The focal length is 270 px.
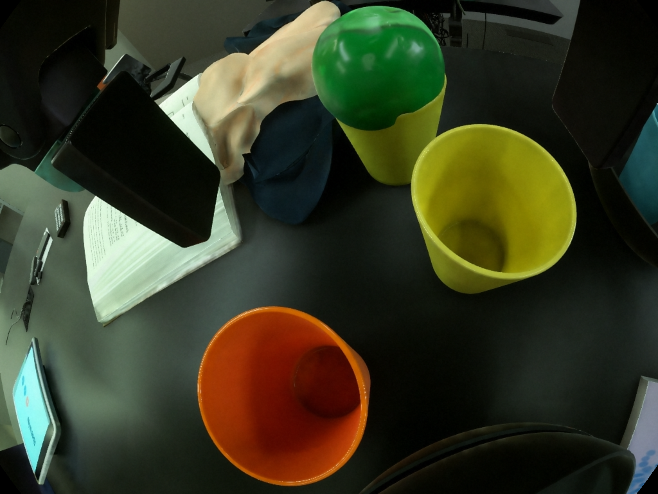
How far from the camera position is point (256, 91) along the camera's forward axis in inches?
8.02

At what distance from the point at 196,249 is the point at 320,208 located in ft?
0.385

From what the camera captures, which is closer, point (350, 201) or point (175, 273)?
point (350, 201)

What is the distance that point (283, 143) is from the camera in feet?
0.753

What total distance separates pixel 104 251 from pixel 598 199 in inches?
19.88

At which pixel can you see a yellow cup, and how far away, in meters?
(420, 128), 0.140 meters

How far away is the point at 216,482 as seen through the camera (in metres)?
0.156

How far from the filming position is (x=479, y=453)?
6.8 centimetres

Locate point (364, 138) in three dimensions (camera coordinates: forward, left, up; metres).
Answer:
(0.154, -0.021, 0.065)

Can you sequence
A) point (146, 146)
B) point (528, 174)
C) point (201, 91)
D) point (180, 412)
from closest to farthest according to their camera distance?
1. point (146, 146)
2. point (528, 174)
3. point (180, 412)
4. point (201, 91)

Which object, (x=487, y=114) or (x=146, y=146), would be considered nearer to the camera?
(x=146, y=146)

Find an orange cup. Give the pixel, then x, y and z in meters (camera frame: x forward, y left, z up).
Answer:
[293, 367], at (0.171, 0.024, -0.082)

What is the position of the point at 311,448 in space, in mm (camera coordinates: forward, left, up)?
(110, 9, -100)

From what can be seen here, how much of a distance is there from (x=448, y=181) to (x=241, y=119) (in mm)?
189

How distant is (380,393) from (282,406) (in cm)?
6.3

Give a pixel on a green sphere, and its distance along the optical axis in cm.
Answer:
(355, 61), 10.5 cm

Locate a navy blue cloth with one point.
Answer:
(279, 159)

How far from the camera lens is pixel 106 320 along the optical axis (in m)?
0.256

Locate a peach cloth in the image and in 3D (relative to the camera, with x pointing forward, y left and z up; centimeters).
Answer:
[282,65], at (19.0, 3.9, 15.1)

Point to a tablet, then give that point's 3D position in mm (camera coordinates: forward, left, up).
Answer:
(36,343), at (298, 605, -199)

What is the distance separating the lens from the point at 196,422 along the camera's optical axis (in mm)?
182

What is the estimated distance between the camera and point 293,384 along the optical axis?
6.67 inches

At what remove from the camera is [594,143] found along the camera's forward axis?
34 millimetres
